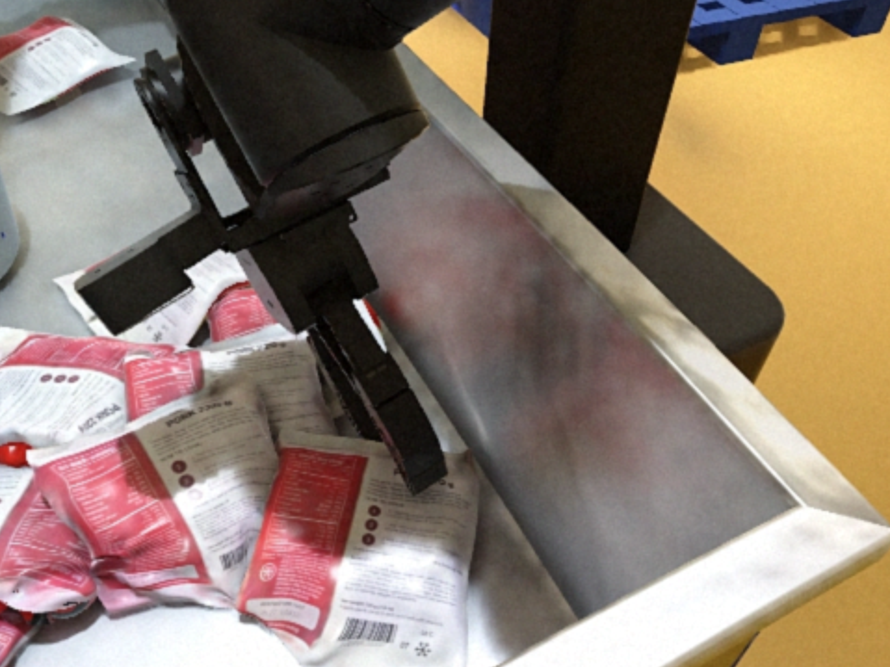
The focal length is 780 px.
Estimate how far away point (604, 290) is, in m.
0.349
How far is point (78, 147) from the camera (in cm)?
79.0
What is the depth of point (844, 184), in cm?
188.8
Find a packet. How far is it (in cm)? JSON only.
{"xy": [348, 515], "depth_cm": 50.1}
